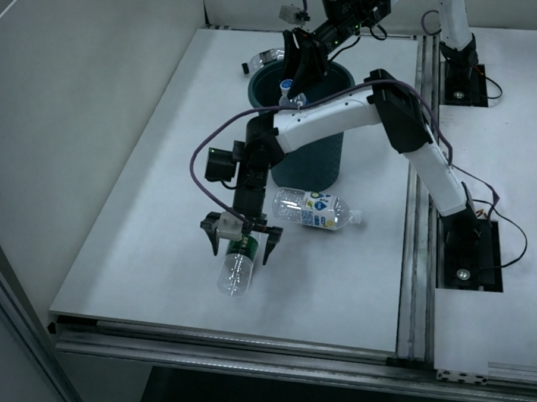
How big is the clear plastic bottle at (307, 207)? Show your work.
Real size ≈ 18.2 cm
Opposite edges: (272, 201), (354, 216)
Apparent size = √((354 - 272)² + (216 - 201)²) = 83 px
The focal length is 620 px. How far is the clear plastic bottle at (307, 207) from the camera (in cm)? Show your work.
Distance from the camera = focal length × real size / apparent size = 620 × 18.2 / 83 = 136.0 cm
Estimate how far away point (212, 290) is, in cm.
128.0
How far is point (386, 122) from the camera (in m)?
1.016
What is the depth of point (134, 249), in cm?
136.5
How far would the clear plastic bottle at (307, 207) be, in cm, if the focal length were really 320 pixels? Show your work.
Distance from the camera = focal length × real size / apparent size = 320 × 18.2 / 83 = 70.2 cm
